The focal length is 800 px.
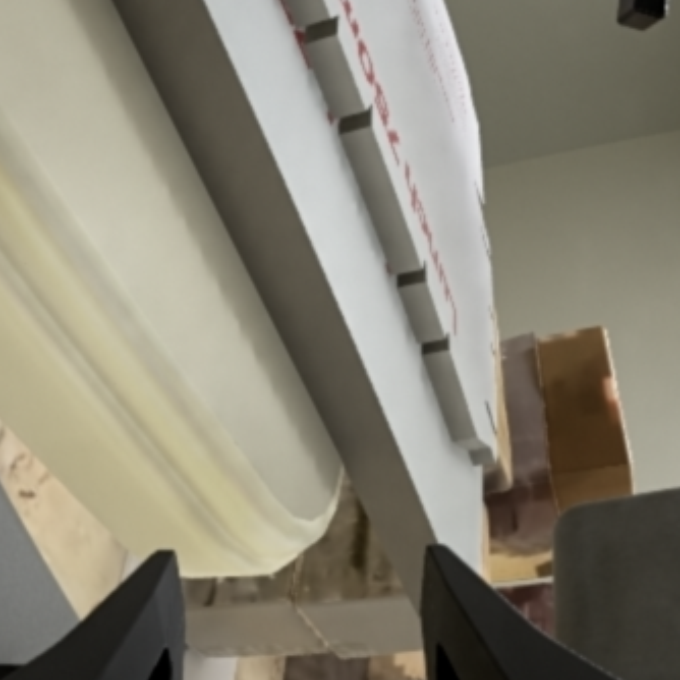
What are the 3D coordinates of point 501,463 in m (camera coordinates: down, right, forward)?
(0.221, 0.295, 1.419)

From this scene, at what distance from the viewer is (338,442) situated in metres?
0.225

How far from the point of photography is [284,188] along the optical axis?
0.578 feet

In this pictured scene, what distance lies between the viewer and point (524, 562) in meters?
1.823

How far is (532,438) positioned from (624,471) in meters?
0.213

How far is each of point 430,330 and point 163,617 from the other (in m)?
0.181

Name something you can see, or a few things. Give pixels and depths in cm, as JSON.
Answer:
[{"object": "brown parcel", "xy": [593, 408], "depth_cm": 170.1}]

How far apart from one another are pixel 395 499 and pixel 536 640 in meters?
0.161

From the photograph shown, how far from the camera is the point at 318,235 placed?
0.624ft

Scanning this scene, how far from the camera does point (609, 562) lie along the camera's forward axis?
0.403 m

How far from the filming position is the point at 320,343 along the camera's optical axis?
0.666 feet

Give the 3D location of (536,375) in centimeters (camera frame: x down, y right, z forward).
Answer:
(7.9, 45.5, 180.9)

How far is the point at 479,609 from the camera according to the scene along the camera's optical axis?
8.7cm

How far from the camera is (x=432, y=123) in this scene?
347 millimetres
